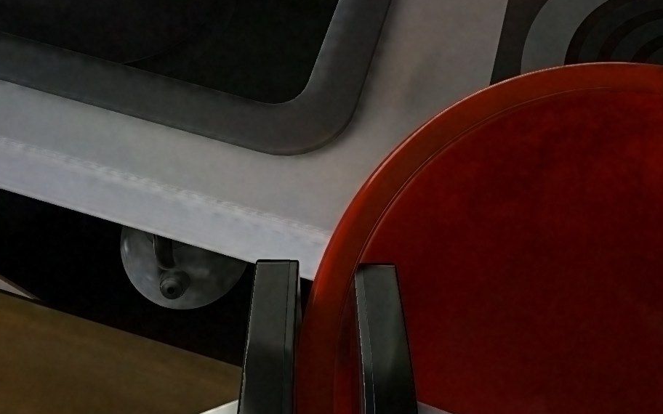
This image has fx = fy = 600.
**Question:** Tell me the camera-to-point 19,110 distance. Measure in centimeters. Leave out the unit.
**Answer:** 17.2

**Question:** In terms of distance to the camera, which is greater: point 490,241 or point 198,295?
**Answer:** point 198,295

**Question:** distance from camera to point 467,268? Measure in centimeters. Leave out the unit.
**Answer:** 13.1

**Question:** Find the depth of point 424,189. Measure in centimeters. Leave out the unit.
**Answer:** 10.8

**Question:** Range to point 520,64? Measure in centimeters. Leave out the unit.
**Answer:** 18.7

